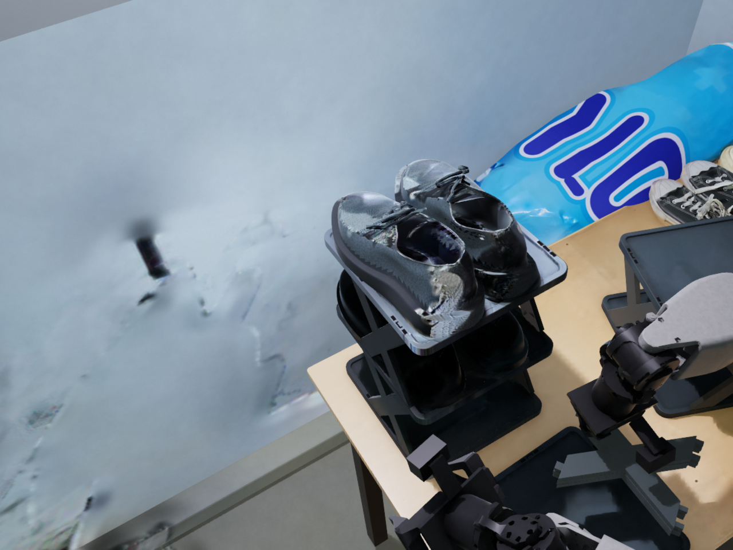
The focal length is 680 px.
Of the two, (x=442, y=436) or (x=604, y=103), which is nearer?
(x=442, y=436)

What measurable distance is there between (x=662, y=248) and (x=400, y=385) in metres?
0.530

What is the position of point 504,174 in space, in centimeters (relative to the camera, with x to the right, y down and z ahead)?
(32.3, -23.5, 159.2)

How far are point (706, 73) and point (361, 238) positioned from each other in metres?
1.100

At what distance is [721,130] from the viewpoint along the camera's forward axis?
60.13 inches

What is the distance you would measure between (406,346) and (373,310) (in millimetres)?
115

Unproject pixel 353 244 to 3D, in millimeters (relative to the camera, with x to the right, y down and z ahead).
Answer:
(-17, -41, 923)

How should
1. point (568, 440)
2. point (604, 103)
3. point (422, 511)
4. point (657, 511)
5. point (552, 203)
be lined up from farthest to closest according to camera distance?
point (604, 103), point (552, 203), point (568, 440), point (657, 511), point (422, 511)

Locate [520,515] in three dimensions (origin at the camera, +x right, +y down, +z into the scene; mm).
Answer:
(153, 239, 676)

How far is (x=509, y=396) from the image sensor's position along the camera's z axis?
3.846ft

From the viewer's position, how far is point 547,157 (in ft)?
5.179

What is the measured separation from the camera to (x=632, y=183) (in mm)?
1495

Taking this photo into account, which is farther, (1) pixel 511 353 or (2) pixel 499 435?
(2) pixel 499 435

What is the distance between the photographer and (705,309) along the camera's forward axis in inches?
31.90

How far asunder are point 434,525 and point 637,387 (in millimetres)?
288

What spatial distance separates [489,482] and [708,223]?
2.243 feet

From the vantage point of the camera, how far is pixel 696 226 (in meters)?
1.183

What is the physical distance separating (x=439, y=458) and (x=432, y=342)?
0.158 metres

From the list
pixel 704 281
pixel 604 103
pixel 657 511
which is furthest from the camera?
pixel 604 103

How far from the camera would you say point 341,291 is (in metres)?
1.088

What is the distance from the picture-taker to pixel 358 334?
1053 millimetres

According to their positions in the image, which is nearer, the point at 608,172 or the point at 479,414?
the point at 479,414

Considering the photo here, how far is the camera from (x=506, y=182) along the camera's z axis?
61.81 inches
